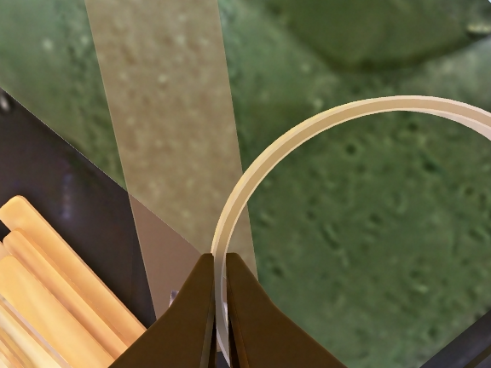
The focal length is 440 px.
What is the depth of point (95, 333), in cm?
15.2
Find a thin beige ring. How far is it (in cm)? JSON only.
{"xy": [236, 202], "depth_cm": 10.9}
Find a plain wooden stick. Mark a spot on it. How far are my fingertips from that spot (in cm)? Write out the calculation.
Where the fingertips would meet: pixel (220, 271), depth ≈ 11.8 cm
Plain wooden stick: pixel (15, 275), depth ≈ 14.7 cm
Ahead = object depth - fingertip depth = 14.7 - 11.8 = 2.9 cm
Right of the fingertips ≈ -6.7 cm
Down from the fingertips ≈ 0.7 cm
Distance = sqrt(ahead^2 + right^2 + down^2) = sqrt(2.9^2 + (-6.7)^2 + 0.7^2) = 7.3 cm
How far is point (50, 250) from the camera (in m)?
0.148
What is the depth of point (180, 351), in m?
0.066
